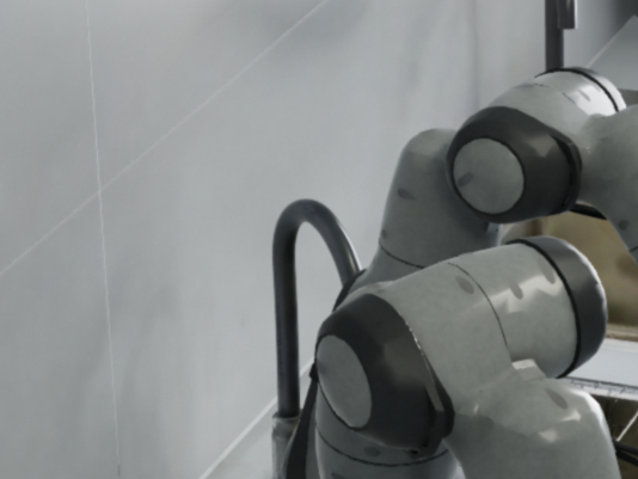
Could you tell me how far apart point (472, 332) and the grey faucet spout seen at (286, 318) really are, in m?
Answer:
1.13
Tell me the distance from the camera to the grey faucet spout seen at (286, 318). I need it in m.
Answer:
3.40
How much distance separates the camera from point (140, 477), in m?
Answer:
3.38
